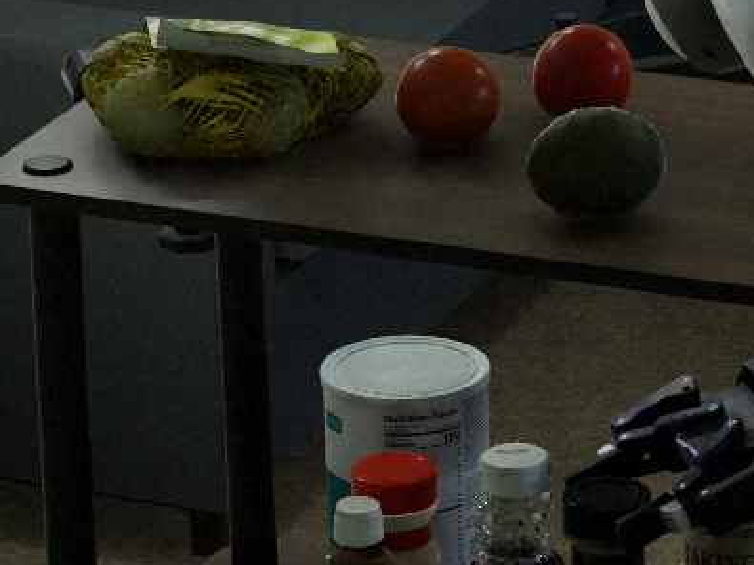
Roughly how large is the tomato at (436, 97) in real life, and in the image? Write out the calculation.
True size ≈ 5.9 cm
Edge pixels: (395, 97), (499, 97)
Apparent size = 499 - 395 = 104 px
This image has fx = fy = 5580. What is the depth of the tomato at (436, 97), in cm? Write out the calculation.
Depth = focal length * true size / apparent size = 5580 * 5.9 / 104 = 316.6 cm
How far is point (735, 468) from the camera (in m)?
3.261
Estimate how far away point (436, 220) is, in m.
3.066
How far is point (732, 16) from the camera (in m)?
3.537
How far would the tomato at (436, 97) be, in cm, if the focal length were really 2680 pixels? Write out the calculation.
Depth = focal length * true size / apparent size = 2680 * 5.9 / 104 = 152.0 cm
